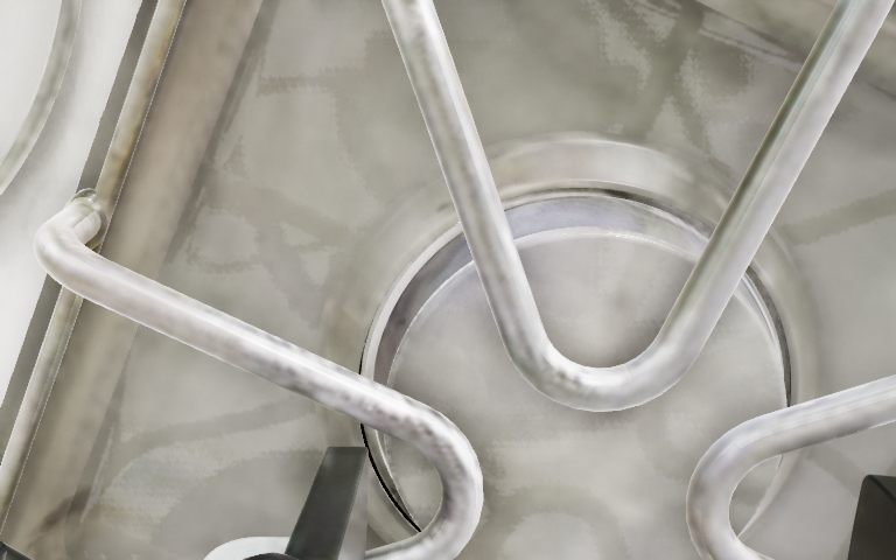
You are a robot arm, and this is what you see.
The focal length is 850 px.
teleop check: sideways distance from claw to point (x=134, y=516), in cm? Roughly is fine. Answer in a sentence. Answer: The left/right gap between the gripper fingers and point (x=134, y=516) measures 11 centimetres to the left.
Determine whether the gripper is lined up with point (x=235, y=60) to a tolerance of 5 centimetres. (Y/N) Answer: N.
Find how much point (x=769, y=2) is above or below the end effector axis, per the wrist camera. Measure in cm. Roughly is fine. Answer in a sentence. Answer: For the arm to point straight at point (x=769, y=2), its up/down shift in the gripper's own frame is 9 centimetres up.
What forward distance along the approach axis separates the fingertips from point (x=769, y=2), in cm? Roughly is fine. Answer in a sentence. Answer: The forward distance from the fingertips along the tool axis to point (x=769, y=2) is 3 centimetres.
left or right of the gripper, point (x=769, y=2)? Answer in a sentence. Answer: To grasp point (x=769, y=2), the jaws have to slide right.
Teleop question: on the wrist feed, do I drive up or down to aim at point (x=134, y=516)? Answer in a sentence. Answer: In the camera picture, the vertical way to aim at point (x=134, y=516) is down.
